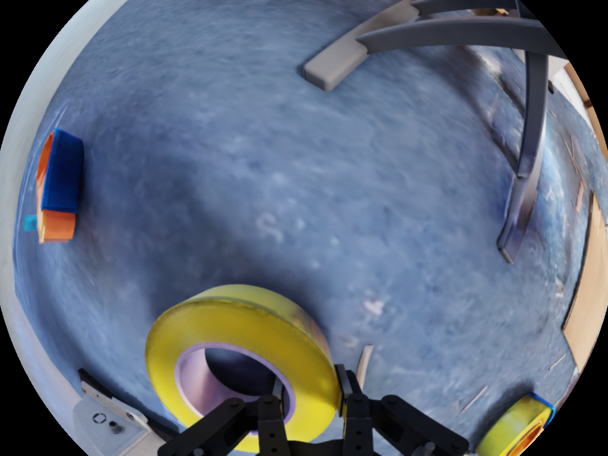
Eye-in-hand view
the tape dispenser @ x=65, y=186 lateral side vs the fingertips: left
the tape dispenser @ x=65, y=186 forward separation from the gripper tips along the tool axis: 12 millimeters
